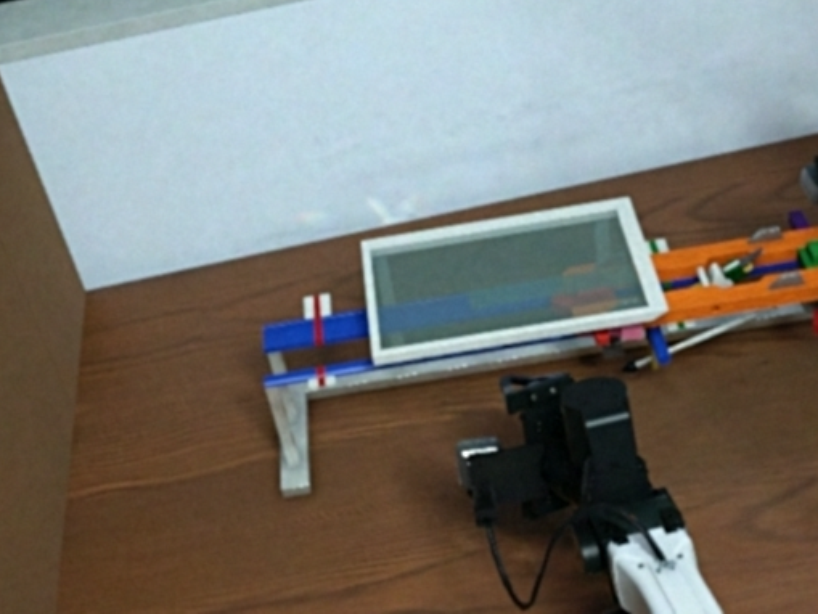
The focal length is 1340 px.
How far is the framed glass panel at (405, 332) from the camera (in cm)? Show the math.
Real size: about 43.2 cm
Edge pixels: (268, 399), (636, 221)
Apparent size = sqrt((636 - 268)^2 + (399 - 221)^2) = 409 px
Depth = focal length * real size / apparent size = 1340 * 43.2 / 409 = 141.5 cm
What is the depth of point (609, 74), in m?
1.700
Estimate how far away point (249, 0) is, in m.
1.558
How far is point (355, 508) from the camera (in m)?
1.438
